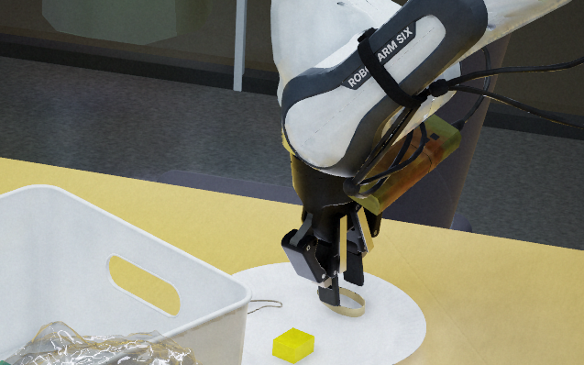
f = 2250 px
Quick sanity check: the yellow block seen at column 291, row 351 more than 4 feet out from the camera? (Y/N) Y
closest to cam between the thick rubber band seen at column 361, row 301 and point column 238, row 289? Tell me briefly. The nearer one is point column 238, row 289.
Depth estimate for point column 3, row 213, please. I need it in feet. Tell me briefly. Roughly 6.7 feet.
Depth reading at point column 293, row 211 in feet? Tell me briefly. Maybe 7.9 feet.
